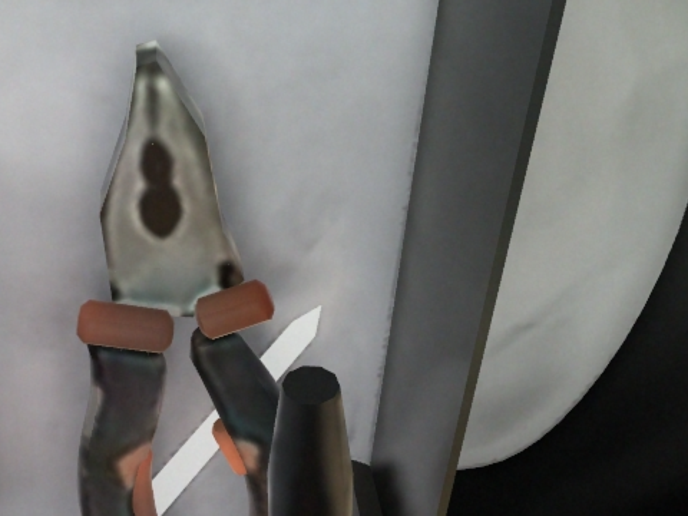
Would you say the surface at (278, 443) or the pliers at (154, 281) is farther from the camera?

The pliers at (154, 281)

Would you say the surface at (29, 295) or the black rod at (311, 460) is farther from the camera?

The surface at (29, 295)

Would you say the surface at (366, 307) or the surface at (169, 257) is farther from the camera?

The surface at (366, 307)

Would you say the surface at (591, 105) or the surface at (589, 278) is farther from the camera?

The surface at (589, 278)

